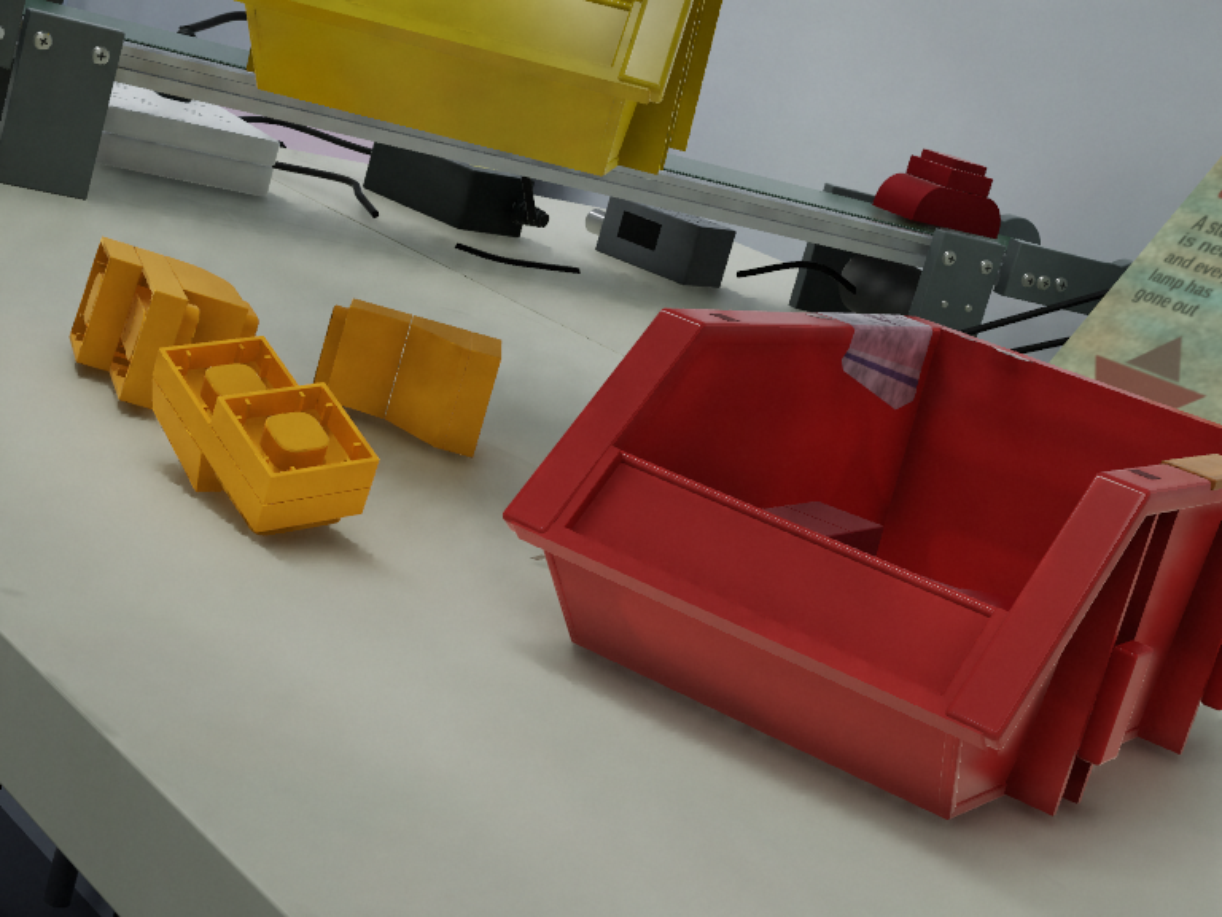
nearer the camera, the slanted orange block near column 374, row 343 or the red bin near column 667, row 593 = The red bin
the slanted orange block near column 374, row 343 - width = 1.3 inches
the orange block near column 234, row 395 width (real) = 1.6 inches
